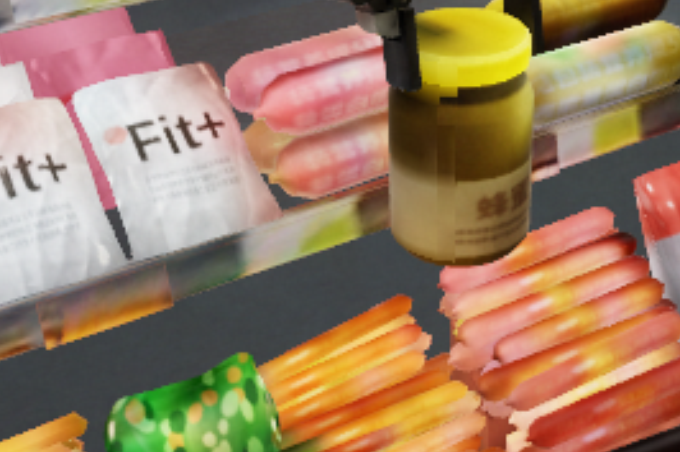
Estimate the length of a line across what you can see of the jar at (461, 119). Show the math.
Real span: about 12.3 cm
Edges: (461, 8), (461, 268)
Span in the image = 268 - 8 = 260 px
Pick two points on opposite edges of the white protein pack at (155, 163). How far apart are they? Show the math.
Real span: about 10.5 cm
Edges: (110, 181), (240, 130)
Span in the image = sqrt((240 - 110)^2 + (181 - 130)^2) = 140 px
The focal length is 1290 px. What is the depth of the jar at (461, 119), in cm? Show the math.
Distance = focal length * real span / span in the image = 1290 * 12.3 / 260 = 61.0 cm
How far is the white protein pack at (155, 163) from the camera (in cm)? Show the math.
Distance = focal length * real span / span in the image = 1290 * 10.5 / 140 = 96.8 cm
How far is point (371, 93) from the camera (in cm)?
97.4
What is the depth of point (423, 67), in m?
0.571
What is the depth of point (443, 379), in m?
1.065
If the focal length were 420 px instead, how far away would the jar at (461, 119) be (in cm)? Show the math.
Distance = focal length * real span / span in the image = 420 * 12.3 / 260 = 19.9 cm
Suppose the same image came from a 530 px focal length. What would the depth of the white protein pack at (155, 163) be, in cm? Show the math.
Distance = focal length * real span / span in the image = 530 * 10.5 / 140 = 39.8 cm
